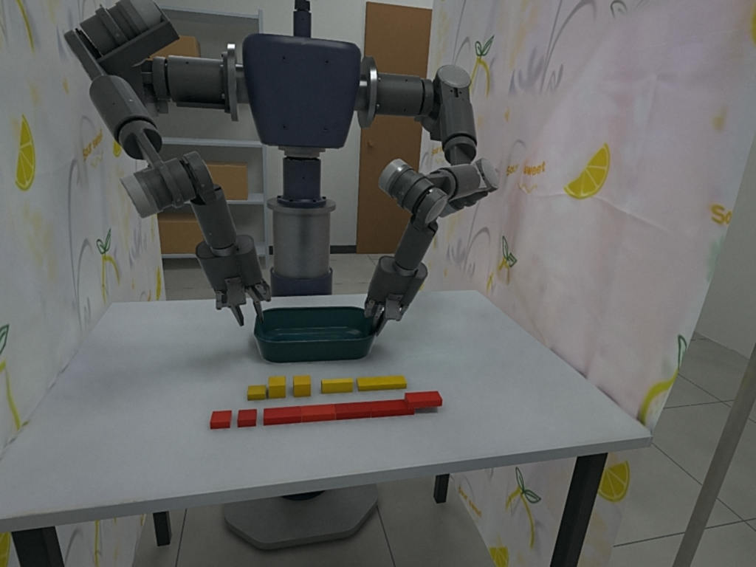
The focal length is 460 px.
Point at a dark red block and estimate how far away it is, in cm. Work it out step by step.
Position in the image: (358, 413)
Edges: (335, 411), (370, 409)
Apparent size = sqrt((370 - 335)^2 + (411 - 409)^2) = 35 px
Physical size ≈ 5.7 cm
Distance = focal length * physical size / apparent size = 460 * 5.7 / 35 = 74.9 cm
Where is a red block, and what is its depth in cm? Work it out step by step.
Position in the image: (307, 416)
Edges: (301, 414), (335, 412)
Apparent size = sqrt((335 - 301)^2 + (414 - 412)^2) = 34 px
Physical size ≈ 5.5 cm
Distance = focal length * physical size / apparent size = 460 * 5.5 / 34 = 74.4 cm
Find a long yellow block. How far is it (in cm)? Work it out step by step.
Position in the image: (387, 382)
Edges: (356, 384), (406, 381)
Apparent size = sqrt((406 - 356)^2 + (384 - 381)^2) = 50 px
Physical size ≈ 9.2 cm
Distance = focal length * physical size / apparent size = 460 * 9.2 / 50 = 84.6 cm
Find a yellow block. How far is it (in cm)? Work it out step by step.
Position in the image: (345, 386)
Edges: (321, 386), (353, 385)
Apparent size = sqrt((353 - 321)^2 + (386 - 385)^2) = 32 px
Physical size ≈ 5.7 cm
Distance = focal length * physical size / apparent size = 460 * 5.7 / 32 = 81.9 cm
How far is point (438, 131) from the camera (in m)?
1.268
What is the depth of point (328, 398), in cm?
80.3
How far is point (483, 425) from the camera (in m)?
0.755
